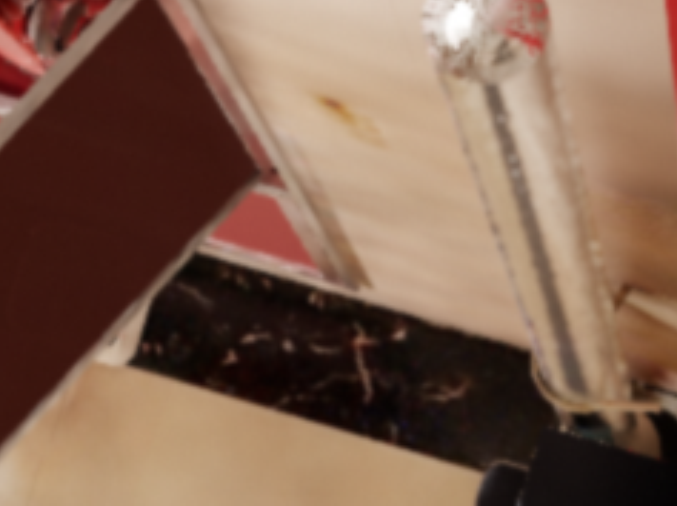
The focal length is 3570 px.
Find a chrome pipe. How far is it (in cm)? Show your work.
Pixel: (538, 224)
Edge pixels: (491, 231), (591, 202)
Span in the image = √((591 - 491)² + (231 - 202)²) = 104 px
Physical span ≈ 11.6 cm
Distance = focal length × physical span / span in the image = 3570 × 11.6 / 104 = 398.2 cm
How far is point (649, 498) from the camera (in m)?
3.58
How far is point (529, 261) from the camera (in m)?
4.07
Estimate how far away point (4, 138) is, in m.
4.17
